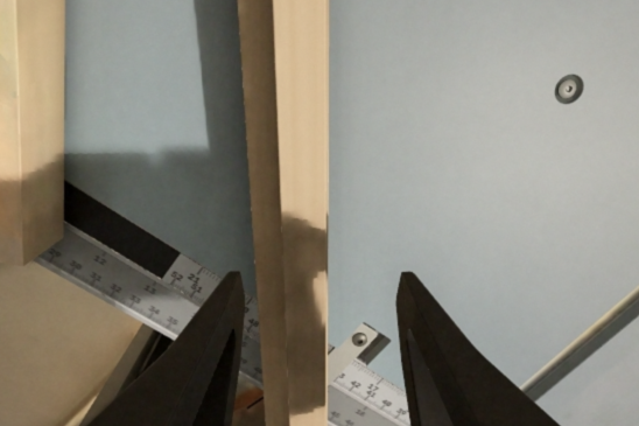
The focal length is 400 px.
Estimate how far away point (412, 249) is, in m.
0.17
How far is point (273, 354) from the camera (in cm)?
15.4
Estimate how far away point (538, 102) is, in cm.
14.7
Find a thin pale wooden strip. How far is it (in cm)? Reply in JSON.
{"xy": [304, 35], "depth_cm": 9.4}
